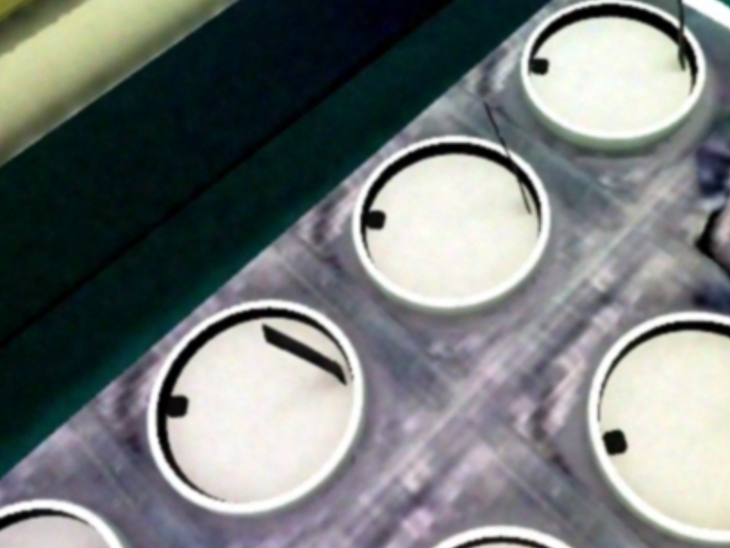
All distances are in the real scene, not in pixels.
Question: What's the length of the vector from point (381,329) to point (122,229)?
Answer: 15.7 cm

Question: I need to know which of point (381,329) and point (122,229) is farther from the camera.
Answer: point (122,229)

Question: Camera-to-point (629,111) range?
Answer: 19.7 cm

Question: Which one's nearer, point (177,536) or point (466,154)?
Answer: point (177,536)

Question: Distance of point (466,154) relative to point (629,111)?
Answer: 4.4 cm

